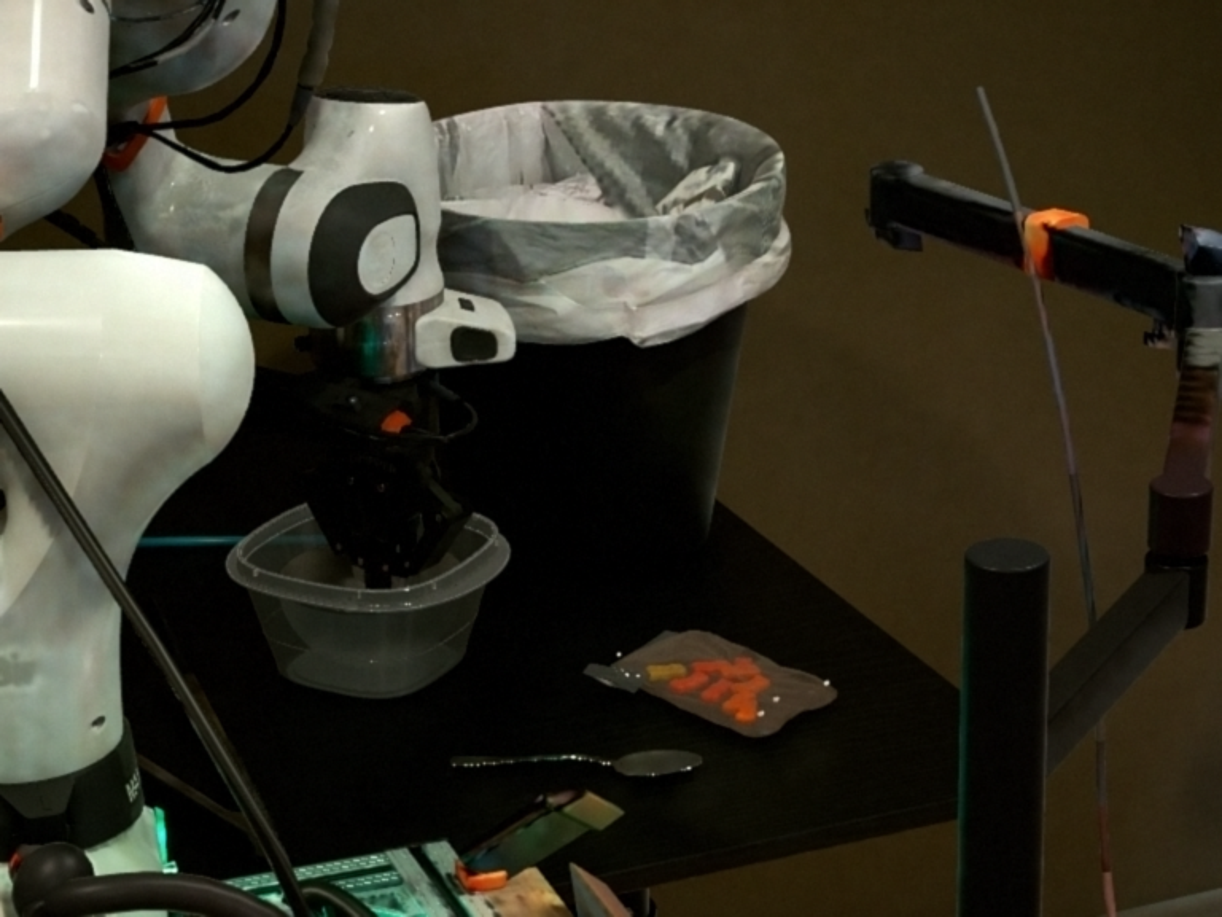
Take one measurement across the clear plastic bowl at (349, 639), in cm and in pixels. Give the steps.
Actual size ≈ 14.9 cm
Opposite edges: (249, 596), (478, 609)
Size in pixels = √((478 - 249)² + (609 - 596)²) = 229 px
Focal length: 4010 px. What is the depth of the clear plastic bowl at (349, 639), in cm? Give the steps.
Distance from the camera = focal length × actual size / size in pixels = 4010 × 14.9 / 229 = 260.9 cm
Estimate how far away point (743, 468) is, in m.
3.247
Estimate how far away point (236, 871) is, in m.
2.353
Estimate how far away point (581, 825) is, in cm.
213.4
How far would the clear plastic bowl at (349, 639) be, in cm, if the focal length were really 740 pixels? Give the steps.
Distance from the camera = focal length × actual size / size in pixels = 740 × 14.9 / 229 = 48.1 cm
